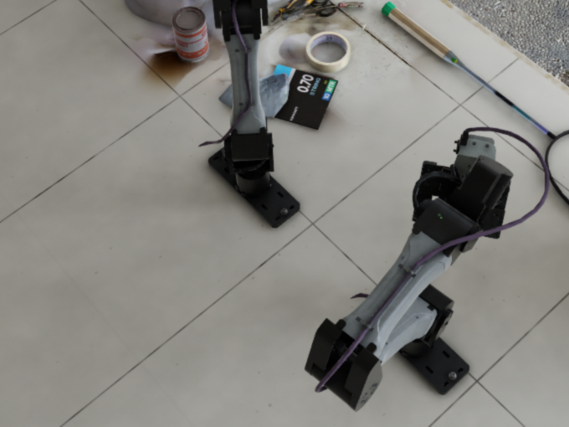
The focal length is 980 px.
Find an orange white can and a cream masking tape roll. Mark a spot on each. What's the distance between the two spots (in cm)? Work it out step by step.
Orange white can: pixel (192, 49), depth ≈ 202.2 cm
Cream masking tape roll: pixel (324, 38), depth ≈ 205.7 cm
Offset across the image ≈ 27.6 cm
Depth offset = 205.7 − 202.2 = 3.5 cm
Distance = √(offset across the image² + depth offset²) = √(27.6² + 3.5²) = 27.8 cm
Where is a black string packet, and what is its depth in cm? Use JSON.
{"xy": [308, 105], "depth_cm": 196.9}
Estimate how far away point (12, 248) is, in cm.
182.2
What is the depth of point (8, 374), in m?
1.678
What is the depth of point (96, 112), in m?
1.995
